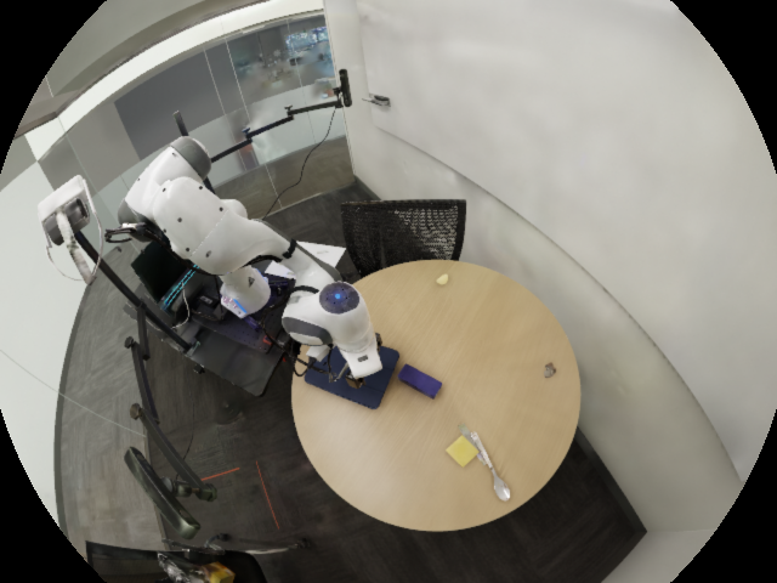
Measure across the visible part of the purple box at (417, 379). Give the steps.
Real span ~ 12.3 cm
Edges: (400, 370), (438, 391)
Apparent span = sqrt((438 - 400)**2 + (391 - 370)**2) = 43 px
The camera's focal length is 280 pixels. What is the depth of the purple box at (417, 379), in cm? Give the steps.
Depth = focal length * real span / apparent span = 280 * 12.3 / 43 = 80.1 cm
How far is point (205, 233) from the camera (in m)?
0.349
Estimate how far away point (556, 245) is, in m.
0.921
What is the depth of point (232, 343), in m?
0.893
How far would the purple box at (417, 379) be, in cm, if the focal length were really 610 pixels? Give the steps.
Depth = focal length * real span / apparent span = 610 * 12.3 / 43 = 174.5 cm
